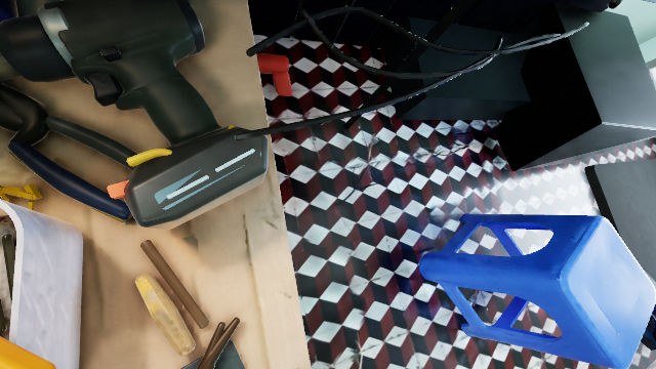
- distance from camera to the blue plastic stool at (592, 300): 63 cm.
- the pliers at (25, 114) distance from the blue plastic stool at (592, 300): 100 cm.
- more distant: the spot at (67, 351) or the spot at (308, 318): The spot at (308, 318).
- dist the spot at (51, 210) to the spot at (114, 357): 13 cm.
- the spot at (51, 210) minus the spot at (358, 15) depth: -73 cm.
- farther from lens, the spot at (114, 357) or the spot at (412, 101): The spot at (412, 101).
